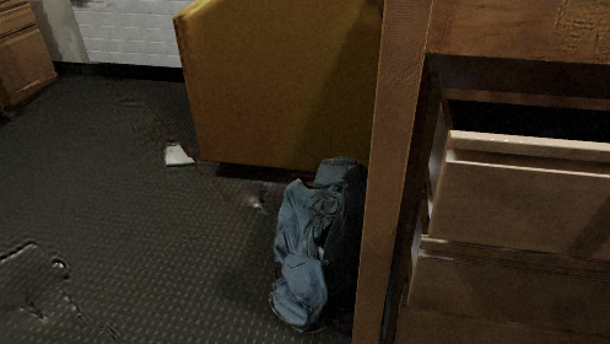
[INFO] camera-nearest of the grey blue clothes at pixel <300, 280> and the spot at pixel <471, 70>: The spot at pixel <471, 70>
[INFO] camera-nearest of the spot at pixel <313, 157> and the spot at pixel <149, 338>: The spot at pixel <149, 338>
[INFO] camera-nearest of the spot at pixel <341, 256> and the spot at pixel <323, 101>: The spot at pixel <341, 256>
[INFO] camera-nearest of the spot at pixel <149, 154> and the spot at pixel <111, 214>: The spot at pixel <111, 214>
